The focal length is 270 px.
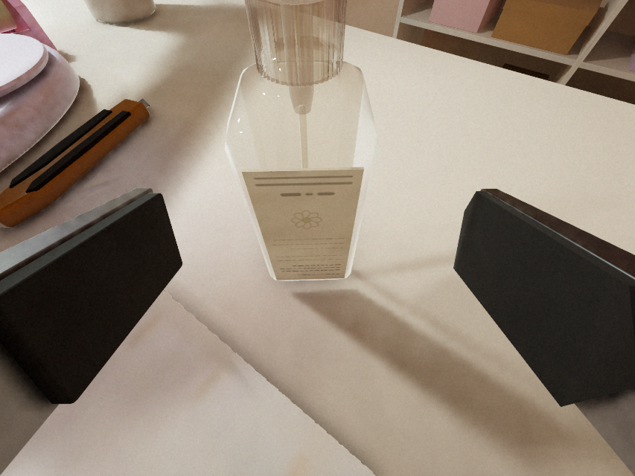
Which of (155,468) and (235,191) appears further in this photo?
(235,191)

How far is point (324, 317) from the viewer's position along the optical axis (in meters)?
0.147

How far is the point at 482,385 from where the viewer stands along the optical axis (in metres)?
0.128

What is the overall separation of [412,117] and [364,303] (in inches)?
7.59

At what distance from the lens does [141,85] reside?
28.6 centimetres

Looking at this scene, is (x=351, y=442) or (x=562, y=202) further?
(x=562, y=202)

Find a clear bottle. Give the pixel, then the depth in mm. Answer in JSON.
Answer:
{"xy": [282, 163], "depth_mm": 82}

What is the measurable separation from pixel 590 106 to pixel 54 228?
0.404m

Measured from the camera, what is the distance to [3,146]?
20.7 cm

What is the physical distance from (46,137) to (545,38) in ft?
4.330

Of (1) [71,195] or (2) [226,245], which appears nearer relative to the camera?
(2) [226,245]

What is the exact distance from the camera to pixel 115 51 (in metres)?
0.332

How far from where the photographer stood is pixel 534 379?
0.424ft

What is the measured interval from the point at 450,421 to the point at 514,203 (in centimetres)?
11.1

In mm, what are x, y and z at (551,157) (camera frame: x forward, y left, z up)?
(220, -196, 67)

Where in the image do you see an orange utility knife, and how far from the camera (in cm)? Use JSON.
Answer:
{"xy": [39, 181], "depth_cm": 18.5}

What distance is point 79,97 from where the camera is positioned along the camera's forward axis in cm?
27.4

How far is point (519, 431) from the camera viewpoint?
118 millimetres

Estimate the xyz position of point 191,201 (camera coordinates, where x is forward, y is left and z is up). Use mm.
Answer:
(195, 92, 26)
